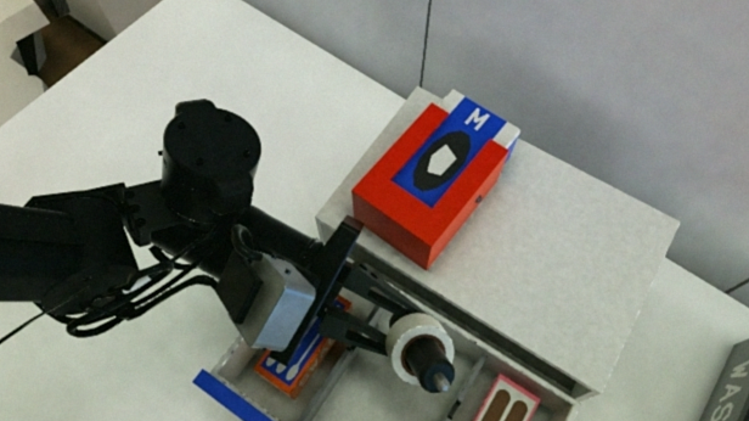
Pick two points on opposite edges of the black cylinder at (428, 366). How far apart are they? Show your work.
True size: about 2.4 cm
Endpoints: (414, 374), (447, 356)
Size in the image = sqrt((447 - 414)^2 + (374 - 356)^2) = 38 px
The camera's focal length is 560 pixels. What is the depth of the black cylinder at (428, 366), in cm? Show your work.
Depth = focal length * true size / size in the image = 560 * 2.4 / 38 = 35.4 cm
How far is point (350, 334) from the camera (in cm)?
41.1
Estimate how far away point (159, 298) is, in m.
0.341
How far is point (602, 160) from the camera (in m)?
0.568
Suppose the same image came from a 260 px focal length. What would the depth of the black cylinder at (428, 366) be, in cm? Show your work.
Depth = focal length * true size / size in the image = 260 * 2.4 / 38 = 16.4 cm
